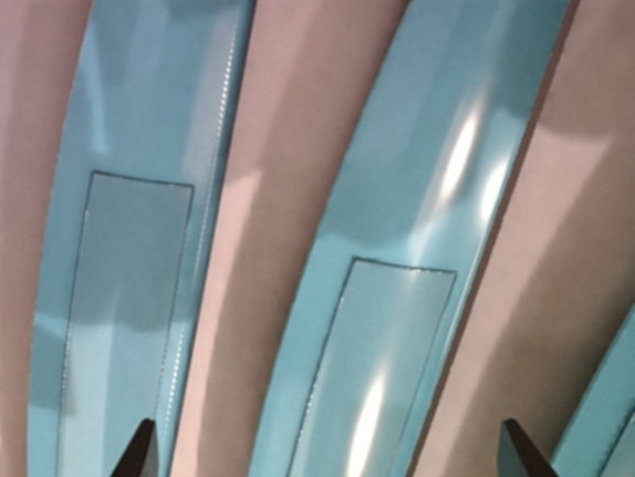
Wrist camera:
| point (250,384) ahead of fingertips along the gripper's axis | 85 mm |
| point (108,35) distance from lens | 224 mm |
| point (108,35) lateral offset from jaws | 57 mm to the left |
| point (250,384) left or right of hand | left |
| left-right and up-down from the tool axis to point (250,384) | 20 mm to the left, 40 mm down |
